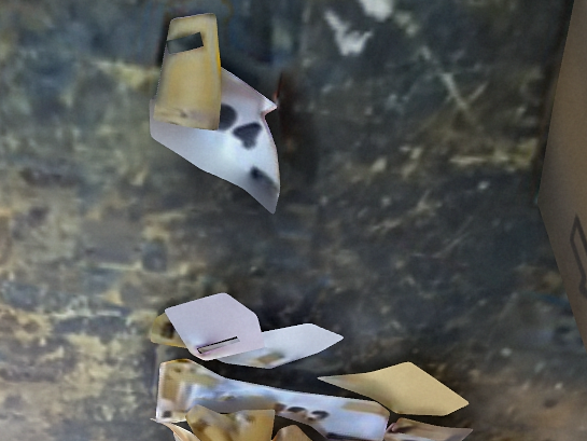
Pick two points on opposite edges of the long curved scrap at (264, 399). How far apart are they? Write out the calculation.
Actual size ≈ 7.7 cm
Edge pixels: (158, 389), (389, 412)
Size in pixels = √((389 − 158)² + (412 − 389)²) = 232 px
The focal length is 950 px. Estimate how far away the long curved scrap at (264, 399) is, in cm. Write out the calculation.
Distance from the camera = focal length × actual size ÷ size in pixels = 950 × 7.7 ÷ 232 = 31.5 cm
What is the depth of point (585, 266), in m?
0.220
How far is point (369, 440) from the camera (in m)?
0.325
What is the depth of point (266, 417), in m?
0.305
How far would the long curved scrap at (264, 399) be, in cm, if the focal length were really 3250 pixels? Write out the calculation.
Distance from the camera = focal length × actual size ÷ size in pixels = 3250 × 7.7 ÷ 232 = 107.9 cm
